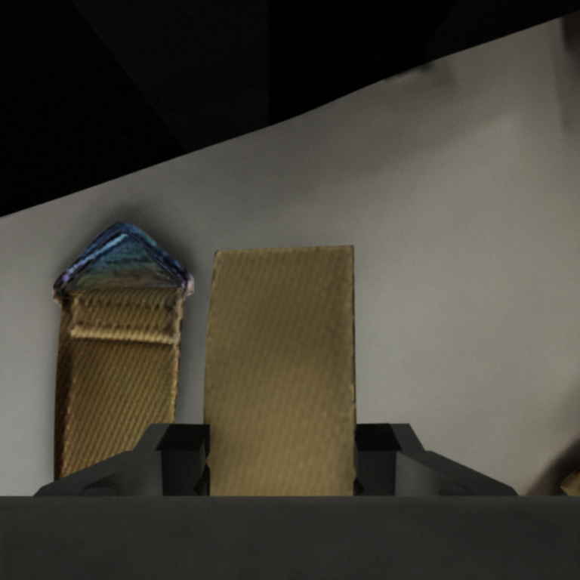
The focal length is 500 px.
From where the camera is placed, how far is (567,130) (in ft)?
0.594

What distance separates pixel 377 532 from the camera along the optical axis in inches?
2.53

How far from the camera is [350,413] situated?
4.48 inches

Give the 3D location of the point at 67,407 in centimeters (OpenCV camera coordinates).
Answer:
(-7.6, 4.0, 17.0)

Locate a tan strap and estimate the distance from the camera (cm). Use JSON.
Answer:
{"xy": [121, 393], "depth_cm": 17.1}

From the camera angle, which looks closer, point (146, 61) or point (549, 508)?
point (549, 508)

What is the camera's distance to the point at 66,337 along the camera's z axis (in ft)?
0.554

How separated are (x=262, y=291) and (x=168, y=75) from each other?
1.512ft

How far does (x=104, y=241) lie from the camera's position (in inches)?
6.58

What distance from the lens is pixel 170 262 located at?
0.558 feet

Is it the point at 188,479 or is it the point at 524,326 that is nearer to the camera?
the point at 188,479

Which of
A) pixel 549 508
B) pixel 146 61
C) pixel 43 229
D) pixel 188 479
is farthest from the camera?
pixel 146 61

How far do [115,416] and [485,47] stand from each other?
18.2cm

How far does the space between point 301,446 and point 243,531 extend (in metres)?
0.053

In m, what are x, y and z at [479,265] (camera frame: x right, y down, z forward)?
(0.070, -0.009, 0.184)

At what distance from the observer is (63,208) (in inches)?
6.79

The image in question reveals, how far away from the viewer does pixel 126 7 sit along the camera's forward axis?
370 mm

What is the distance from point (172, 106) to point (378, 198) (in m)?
0.494
